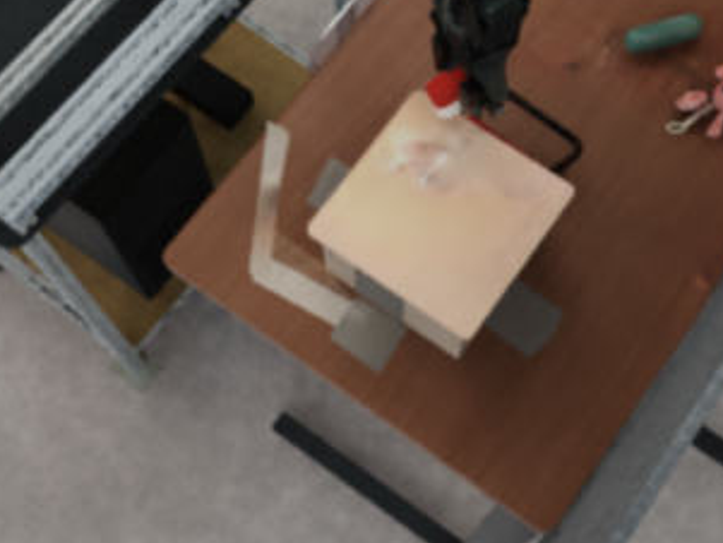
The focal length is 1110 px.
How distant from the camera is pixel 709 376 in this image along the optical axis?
0.606 metres

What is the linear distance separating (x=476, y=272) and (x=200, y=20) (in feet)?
1.202

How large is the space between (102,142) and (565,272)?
17.11 inches

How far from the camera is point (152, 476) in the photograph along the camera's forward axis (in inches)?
62.82

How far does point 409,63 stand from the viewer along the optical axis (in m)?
1.028

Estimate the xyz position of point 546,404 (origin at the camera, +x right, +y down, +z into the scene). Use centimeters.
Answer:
(15.5, 11.1, 92.3)

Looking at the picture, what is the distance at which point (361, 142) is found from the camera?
3.290 feet

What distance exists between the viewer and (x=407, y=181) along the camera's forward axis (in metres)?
0.877

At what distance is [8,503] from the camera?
1.586 metres

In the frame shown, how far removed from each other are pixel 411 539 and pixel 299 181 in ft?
2.438

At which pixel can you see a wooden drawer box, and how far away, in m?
(447,210), 0.869 m

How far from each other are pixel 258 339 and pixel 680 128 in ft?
2.709

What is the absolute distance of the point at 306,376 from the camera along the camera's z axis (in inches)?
64.59

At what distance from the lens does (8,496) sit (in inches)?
62.58

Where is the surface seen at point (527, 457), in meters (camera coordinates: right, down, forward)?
(0.137, 0.153, 0.909)
